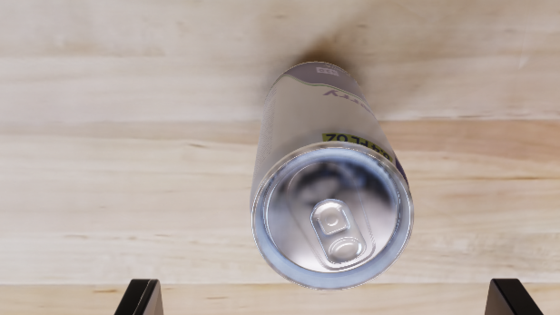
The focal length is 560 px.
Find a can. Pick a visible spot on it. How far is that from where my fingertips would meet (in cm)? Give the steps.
Where the fingertips would meet: at (321, 281), depth ≈ 16.3 cm
Can: at (349, 237), depth ≈ 17.9 cm
Forward = object depth - fingertip depth = 17.9 - 16.3 = 1.6 cm
Right of the fingertips ≈ 1.0 cm
Down from the fingertips ≈ -1.3 cm
Straight-line distance = √(forward² + right² + down²) = √(1.6² + 1.0² + (-1.3)²) = 2.3 cm
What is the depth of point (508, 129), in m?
0.30
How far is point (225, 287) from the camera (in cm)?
34.4
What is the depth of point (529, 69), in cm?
28.7
